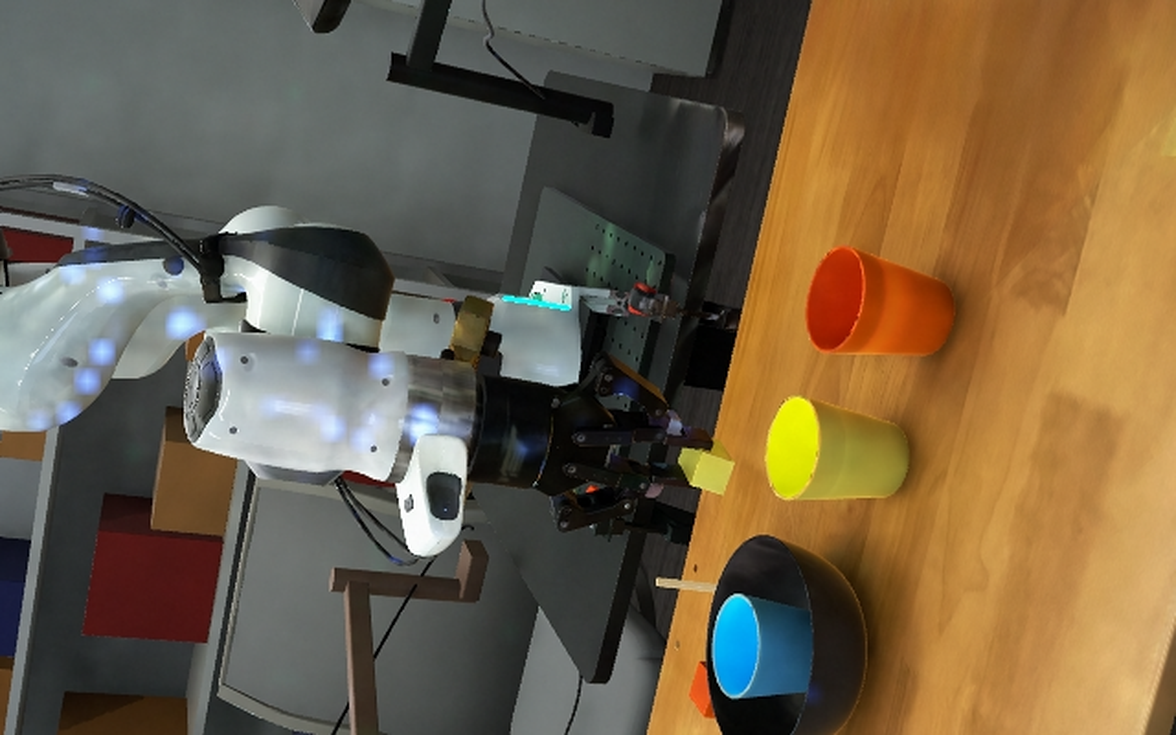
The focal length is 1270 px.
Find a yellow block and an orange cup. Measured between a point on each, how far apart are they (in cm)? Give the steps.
Yellow block: pixel (704, 474), depth ≈ 90.9 cm
Orange cup: pixel (864, 305), depth ≈ 86.3 cm
Offset in the image plane ≈ 15.8 cm
Depth offset = 90.9 − 86.3 = 4.6 cm
Total distance = √(offset in the image plane² + depth offset²) = √(15.8² + 4.6²) = 16.5 cm
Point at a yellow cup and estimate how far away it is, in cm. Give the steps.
Location: (800, 454)
Edges: (766, 447), (907, 447)
Span in pixels = 907 − 766 = 141 px
True span ≈ 10.3 cm
Distance = focal length × true span ÷ span in pixels = 1270 × 10.3 ÷ 141 = 92.8 cm
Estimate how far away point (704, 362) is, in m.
1.590
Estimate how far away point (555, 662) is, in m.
2.151
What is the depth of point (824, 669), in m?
0.894
